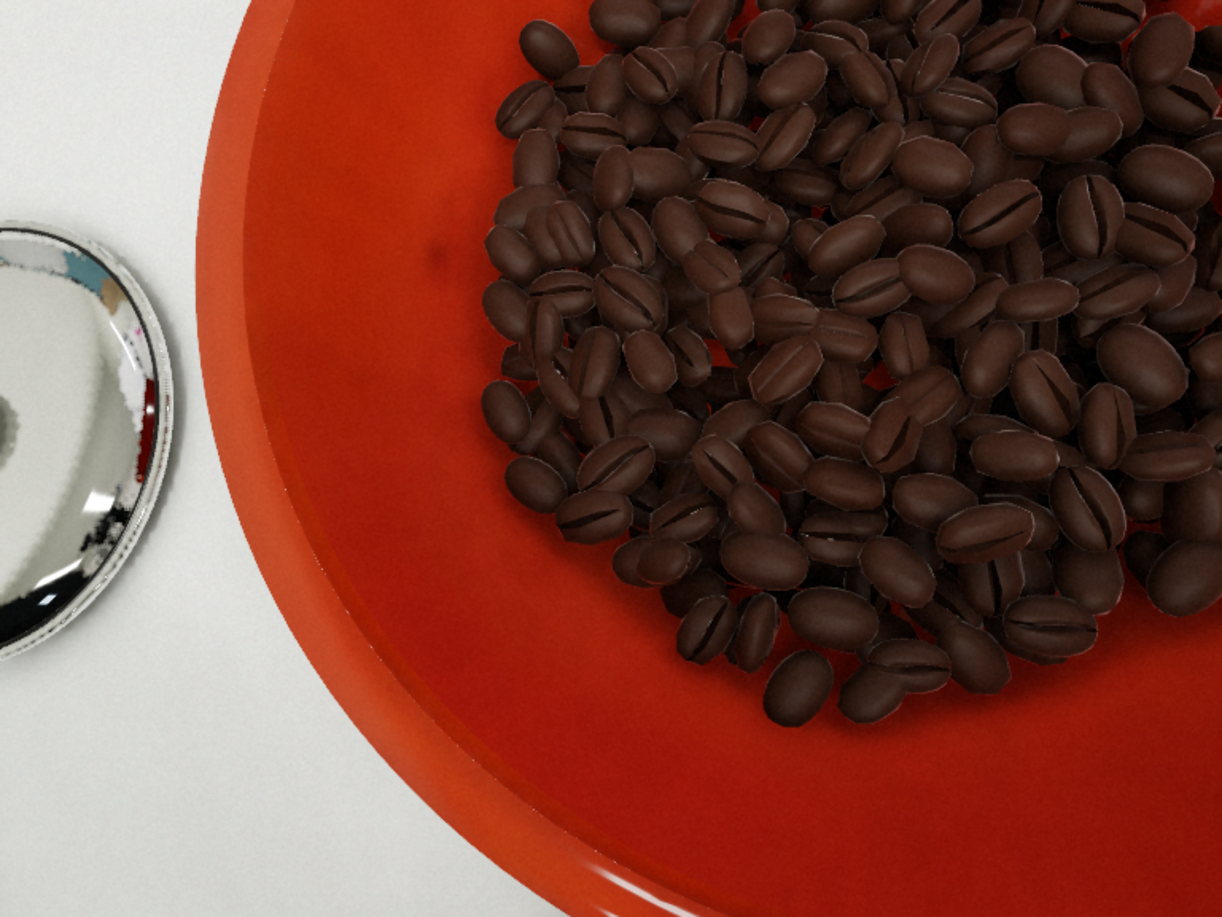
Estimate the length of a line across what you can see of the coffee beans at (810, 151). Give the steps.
Real size ≈ 2.9 cm
Endpoints: (757, 84), (882, 241)
Apparent size = sqrt((882 - 757)^2 + (241 - 84)^2) = 201 px
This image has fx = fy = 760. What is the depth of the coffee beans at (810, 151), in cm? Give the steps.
Distance from the camera = focal length * real size / apparent size = 760 * 2.9 / 201 = 11.0 cm
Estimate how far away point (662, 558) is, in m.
0.099
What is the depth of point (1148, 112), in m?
0.100
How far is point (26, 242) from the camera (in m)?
0.156
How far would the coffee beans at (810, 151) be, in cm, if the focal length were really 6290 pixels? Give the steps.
Distance from the camera = focal length * real size / apparent size = 6290 * 2.9 / 201 = 90.8 cm
